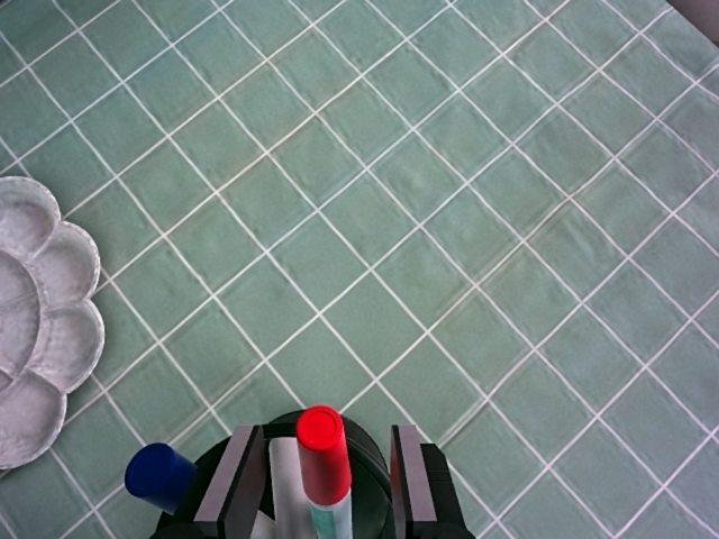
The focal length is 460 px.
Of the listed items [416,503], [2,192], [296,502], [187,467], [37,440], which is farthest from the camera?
[2,192]

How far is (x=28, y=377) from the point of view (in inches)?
10.07

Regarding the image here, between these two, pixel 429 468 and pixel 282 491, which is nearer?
pixel 429 468

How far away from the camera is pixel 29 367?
0.253 meters

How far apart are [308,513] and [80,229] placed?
19.5 centimetres

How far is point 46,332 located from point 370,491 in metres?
0.199

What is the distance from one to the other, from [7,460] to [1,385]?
0.137ft

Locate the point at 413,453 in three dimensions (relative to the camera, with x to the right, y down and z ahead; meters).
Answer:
(0.014, 0.047, 0.120)

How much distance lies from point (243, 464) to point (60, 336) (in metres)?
0.201

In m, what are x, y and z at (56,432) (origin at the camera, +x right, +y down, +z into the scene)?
(-0.155, 0.084, 0.238)

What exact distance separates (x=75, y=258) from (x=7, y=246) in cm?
4.1

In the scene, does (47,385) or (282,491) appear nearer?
(282,491)

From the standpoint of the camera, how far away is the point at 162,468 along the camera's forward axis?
0.130m

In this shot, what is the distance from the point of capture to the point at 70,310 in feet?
0.852

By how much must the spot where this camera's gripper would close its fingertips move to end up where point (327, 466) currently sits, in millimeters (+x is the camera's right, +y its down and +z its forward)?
(0, 2, 3)

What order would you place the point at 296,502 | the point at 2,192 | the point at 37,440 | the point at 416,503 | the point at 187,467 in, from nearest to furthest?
1. the point at 416,503
2. the point at 187,467
3. the point at 296,502
4. the point at 37,440
5. the point at 2,192

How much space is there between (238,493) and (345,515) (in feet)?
0.272

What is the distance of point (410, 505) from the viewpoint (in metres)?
0.103

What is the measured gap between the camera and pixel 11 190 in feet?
0.886

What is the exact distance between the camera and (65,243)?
269 millimetres

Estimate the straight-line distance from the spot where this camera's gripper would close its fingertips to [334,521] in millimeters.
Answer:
58

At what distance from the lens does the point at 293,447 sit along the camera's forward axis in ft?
0.750

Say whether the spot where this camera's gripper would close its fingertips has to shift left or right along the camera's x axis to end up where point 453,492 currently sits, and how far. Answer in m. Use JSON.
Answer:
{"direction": "right", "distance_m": 0.032}

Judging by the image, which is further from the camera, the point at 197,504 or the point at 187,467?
the point at 187,467

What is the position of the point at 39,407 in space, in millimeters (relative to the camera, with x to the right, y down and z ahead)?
(-174, 75, 253)

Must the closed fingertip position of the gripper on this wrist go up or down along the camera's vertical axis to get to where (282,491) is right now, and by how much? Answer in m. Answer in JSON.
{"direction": "down", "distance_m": 0.042}

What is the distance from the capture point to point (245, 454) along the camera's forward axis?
119 millimetres
